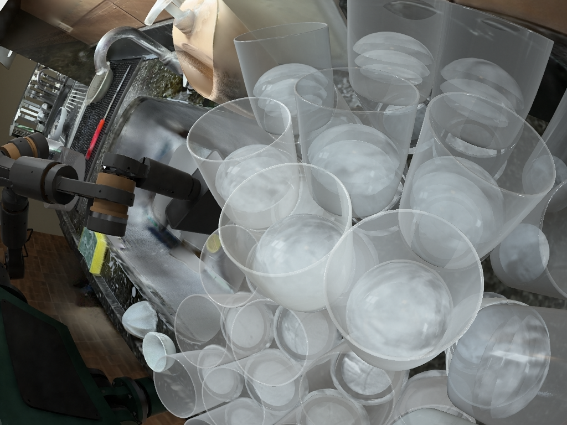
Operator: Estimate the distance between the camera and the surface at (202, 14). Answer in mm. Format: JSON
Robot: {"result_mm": 257}
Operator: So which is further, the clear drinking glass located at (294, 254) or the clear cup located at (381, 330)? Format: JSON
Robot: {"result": "clear drinking glass"}
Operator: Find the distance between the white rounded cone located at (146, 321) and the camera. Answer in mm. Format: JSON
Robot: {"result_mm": 413}
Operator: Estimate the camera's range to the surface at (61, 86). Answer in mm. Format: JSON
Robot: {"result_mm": 1302}
